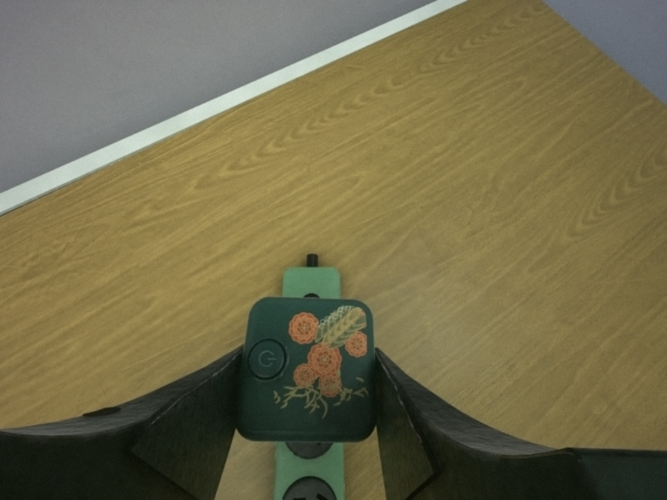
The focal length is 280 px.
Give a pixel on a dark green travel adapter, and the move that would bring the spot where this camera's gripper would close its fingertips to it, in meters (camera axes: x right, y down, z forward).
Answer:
(288, 394), offset (-0.007, 0.014, -0.024)

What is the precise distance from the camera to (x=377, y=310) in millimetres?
243

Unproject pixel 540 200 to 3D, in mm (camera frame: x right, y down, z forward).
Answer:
(208, -50, 283)

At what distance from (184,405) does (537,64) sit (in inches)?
18.52

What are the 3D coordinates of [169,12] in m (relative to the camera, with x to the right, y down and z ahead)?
(-0.132, -0.191, 0.226)

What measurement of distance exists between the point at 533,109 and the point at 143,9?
387 mm

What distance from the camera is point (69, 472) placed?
45mm

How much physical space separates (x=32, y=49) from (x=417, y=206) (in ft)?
1.052

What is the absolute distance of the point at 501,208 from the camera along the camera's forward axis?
10.95 inches

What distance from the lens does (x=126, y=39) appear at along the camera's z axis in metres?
0.225

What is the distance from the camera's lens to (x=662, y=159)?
306mm

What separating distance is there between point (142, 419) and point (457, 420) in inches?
2.91

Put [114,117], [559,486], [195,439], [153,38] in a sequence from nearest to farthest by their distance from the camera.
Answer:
[559,486] < [195,439] < [153,38] < [114,117]

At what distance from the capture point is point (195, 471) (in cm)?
8.5

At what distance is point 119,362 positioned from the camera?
221mm

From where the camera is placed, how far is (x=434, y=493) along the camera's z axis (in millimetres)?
65

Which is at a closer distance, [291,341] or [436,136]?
[291,341]

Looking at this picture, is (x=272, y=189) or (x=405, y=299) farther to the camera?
(x=272, y=189)
